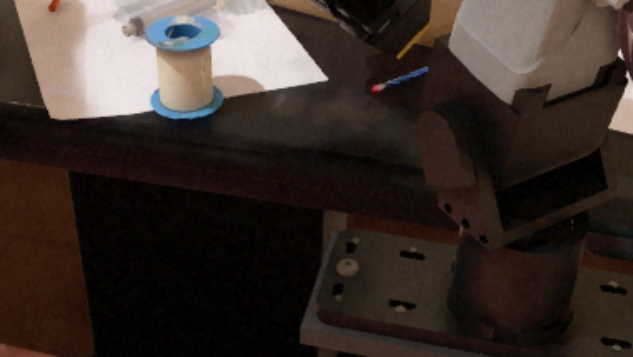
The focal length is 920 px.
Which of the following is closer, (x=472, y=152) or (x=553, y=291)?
(x=472, y=152)

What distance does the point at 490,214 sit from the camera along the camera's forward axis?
16.59 inches

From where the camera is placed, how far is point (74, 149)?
0.681 meters

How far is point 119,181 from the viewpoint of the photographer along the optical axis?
1.097 m

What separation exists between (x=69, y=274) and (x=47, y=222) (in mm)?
157

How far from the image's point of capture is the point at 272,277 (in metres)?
1.130

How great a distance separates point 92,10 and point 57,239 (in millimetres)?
961

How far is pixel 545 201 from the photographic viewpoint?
44.5cm

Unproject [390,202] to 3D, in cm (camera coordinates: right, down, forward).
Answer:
(5.2, 1.7, 64.8)

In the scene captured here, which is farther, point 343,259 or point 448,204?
point 343,259

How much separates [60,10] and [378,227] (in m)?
1.028

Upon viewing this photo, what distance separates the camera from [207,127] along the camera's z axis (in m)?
0.668

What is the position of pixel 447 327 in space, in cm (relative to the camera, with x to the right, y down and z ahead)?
(6.7, 7.6, 47.6)

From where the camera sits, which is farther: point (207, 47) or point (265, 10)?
point (265, 10)

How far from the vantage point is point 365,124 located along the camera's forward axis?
2.221ft

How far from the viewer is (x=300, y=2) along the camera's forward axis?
0.816 meters

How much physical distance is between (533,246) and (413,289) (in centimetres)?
8.2

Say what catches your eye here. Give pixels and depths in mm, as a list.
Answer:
- spool (172, 94): 669 mm
